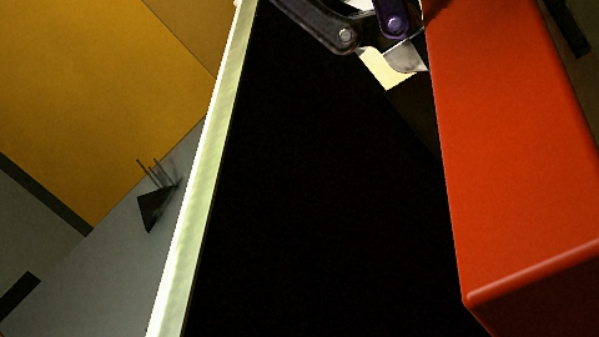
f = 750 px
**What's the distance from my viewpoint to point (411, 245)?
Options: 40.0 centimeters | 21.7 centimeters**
40.0 centimeters

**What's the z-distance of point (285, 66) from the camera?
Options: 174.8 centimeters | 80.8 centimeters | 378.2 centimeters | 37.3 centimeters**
37.3 centimeters

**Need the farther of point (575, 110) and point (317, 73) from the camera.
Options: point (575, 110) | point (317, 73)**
point (317, 73)

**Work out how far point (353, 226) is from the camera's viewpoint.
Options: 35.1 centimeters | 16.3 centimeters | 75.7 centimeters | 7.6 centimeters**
35.1 centimeters

